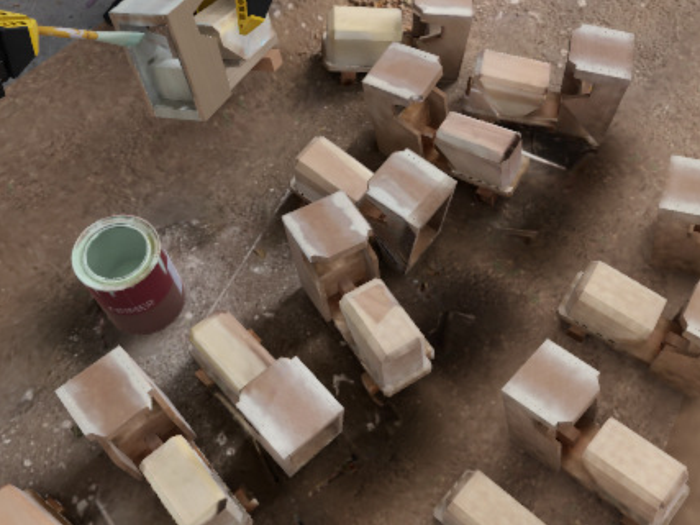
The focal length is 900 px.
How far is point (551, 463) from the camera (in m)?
1.221
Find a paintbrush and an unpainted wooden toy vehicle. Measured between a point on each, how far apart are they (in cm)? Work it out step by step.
Paintbrush: at (133, 38), depth ≈ 117.9 cm
Unpainted wooden toy vehicle: at (177, 471), depth ≈ 113.4 cm
Difference across the image ≈ 56.0 cm
Depth difference = 117.9 − 113.4 = 4.5 cm
Straight-line distance = √(difference across the image² + depth difference²) = √(56.0² + 4.5²) = 56.2 cm
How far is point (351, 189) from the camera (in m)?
1.340
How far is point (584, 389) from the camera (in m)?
1.127
